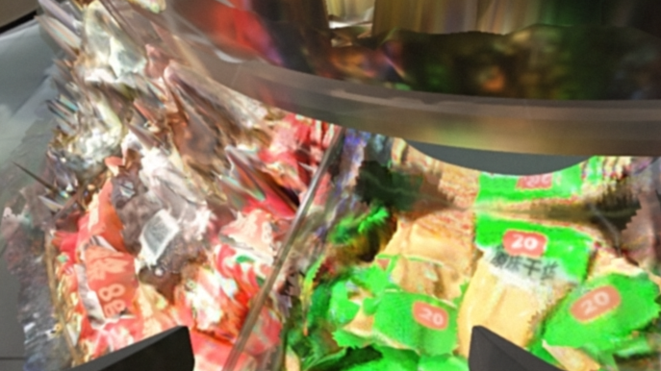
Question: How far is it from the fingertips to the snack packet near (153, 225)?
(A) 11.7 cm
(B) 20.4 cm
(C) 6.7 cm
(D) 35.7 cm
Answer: (B)

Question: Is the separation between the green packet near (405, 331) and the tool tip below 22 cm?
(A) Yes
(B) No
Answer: (A)

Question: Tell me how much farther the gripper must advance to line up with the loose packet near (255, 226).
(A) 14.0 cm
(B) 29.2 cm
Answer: (A)

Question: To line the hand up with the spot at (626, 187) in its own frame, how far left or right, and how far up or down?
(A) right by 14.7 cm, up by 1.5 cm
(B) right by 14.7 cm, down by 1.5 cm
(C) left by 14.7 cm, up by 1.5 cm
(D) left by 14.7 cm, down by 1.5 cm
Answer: (A)

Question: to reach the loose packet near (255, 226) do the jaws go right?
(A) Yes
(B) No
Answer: (B)

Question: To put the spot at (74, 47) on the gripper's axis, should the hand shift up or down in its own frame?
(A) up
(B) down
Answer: (A)

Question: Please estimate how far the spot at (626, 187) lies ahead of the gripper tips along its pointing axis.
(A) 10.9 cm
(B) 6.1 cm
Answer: (A)

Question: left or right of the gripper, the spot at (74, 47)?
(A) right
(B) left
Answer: (B)

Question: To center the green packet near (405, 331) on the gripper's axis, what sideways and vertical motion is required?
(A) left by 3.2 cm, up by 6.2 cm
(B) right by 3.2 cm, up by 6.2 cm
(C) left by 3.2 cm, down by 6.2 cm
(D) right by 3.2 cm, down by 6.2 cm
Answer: (D)

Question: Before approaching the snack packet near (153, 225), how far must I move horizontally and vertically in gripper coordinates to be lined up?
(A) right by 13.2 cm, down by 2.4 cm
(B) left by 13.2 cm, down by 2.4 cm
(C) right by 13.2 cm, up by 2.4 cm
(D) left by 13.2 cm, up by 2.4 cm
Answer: (B)

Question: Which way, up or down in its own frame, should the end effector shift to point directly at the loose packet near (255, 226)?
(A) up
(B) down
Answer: (B)

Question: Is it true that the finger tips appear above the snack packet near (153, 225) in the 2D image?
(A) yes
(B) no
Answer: (B)

